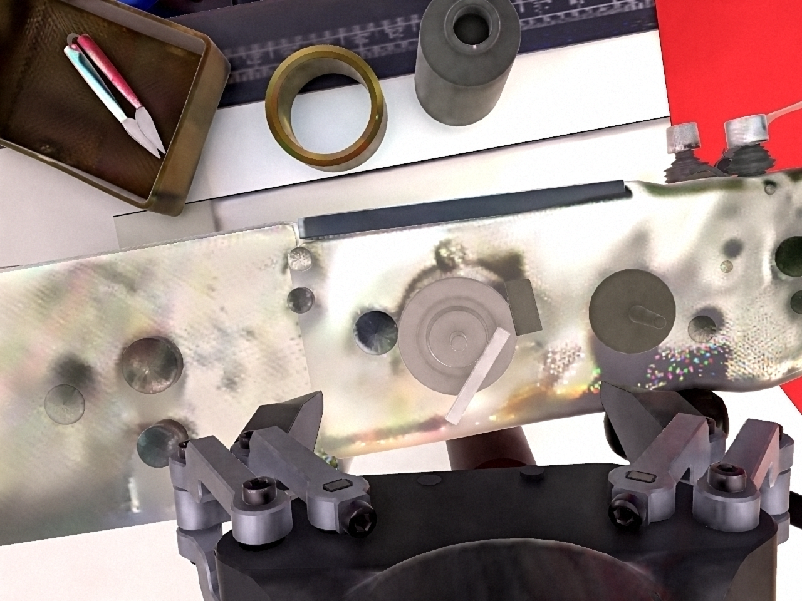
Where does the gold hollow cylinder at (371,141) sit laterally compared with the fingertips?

left by 4.6 centimetres

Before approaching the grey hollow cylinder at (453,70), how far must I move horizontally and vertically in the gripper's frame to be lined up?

right by 0.3 centimetres / up by 12.2 centimetres

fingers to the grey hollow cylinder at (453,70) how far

~20.4 centimetres

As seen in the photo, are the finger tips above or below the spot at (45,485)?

above

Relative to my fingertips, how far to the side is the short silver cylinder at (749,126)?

right by 11.8 centimetres

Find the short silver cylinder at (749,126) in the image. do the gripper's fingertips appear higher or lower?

lower

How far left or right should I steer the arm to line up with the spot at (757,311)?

right by 12.2 centimetres

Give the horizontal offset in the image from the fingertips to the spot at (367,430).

left by 3.5 centimetres

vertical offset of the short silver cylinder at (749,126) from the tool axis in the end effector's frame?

up by 8.8 centimetres

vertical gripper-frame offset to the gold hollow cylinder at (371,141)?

up by 8.9 centimetres

